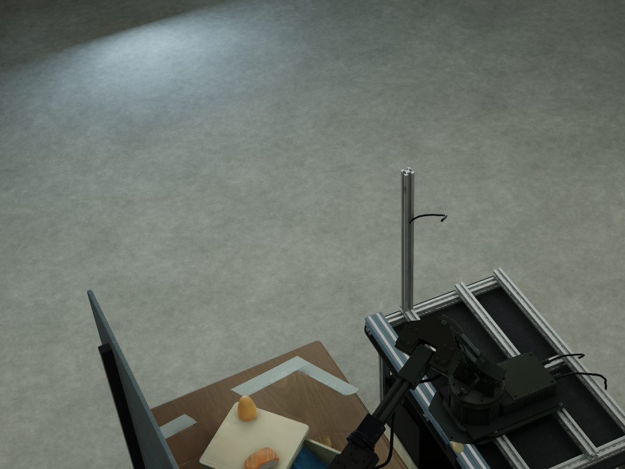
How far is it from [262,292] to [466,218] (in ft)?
2.355

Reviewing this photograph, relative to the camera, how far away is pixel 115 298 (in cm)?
321.2

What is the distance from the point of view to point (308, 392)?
2.047 meters

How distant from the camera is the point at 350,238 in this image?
3.352m

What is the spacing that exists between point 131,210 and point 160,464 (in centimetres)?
184.9

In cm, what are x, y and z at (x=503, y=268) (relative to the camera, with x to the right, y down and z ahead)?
(58.4, 10.4, 321.1)

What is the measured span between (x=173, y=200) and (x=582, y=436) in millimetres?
1945

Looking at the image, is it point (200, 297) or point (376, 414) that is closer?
point (376, 414)

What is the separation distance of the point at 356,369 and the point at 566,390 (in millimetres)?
972

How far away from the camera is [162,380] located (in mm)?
2957

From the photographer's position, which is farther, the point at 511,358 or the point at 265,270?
the point at 265,270

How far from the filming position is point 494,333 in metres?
2.122

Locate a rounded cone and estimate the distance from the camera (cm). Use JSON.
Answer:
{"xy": [244, 409], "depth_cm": 186.0}

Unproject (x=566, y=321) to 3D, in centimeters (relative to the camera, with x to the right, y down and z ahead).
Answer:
(73.4, 25.2, 303.4)

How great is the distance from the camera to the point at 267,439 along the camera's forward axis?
1.843m

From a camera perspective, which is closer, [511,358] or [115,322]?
[511,358]

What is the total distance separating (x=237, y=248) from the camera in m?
3.346

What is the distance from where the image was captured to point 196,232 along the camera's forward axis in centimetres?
341.7
